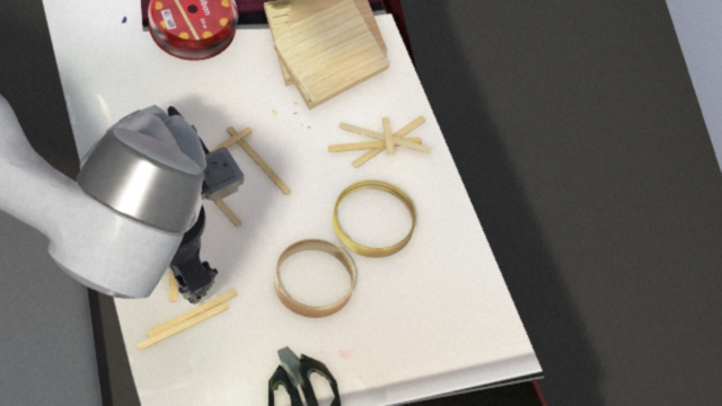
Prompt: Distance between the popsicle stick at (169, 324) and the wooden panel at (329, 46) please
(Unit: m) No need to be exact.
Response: ~0.4 m

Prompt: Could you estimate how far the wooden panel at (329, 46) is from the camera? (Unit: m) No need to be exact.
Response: ~2.4 m

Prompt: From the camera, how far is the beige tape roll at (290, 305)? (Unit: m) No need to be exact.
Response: ~2.2 m

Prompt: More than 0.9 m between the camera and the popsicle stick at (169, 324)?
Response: yes

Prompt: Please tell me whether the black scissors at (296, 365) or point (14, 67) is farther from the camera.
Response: point (14, 67)

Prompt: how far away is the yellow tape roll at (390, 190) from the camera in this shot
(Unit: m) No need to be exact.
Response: ~2.3 m

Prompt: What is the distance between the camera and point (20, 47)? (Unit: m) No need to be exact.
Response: ~3.2 m

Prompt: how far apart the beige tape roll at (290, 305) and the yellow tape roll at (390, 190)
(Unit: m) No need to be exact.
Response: ~0.2 m

